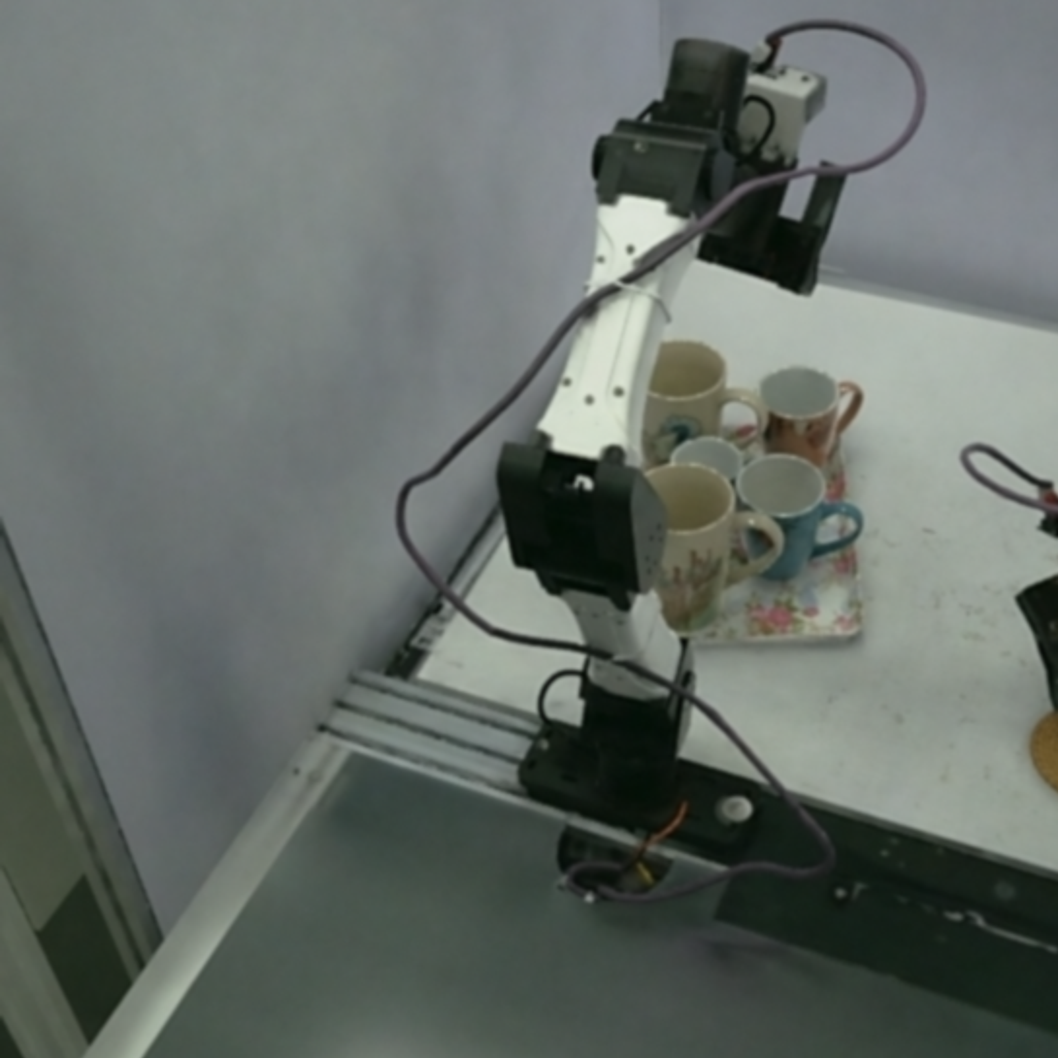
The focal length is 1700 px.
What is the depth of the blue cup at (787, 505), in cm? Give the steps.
True size ~ 10.9 cm
Edges: (760, 458), (817, 557)
Size in pixels = sqrt((817 - 760)**2 + (557 - 458)**2) = 114 px
Distance from the camera = focal length * true size / size in pixels = 1700 * 10.9 / 114 = 162.5 cm
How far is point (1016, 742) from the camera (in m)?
1.470
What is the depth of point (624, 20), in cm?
178.7
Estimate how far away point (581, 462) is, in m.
1.064
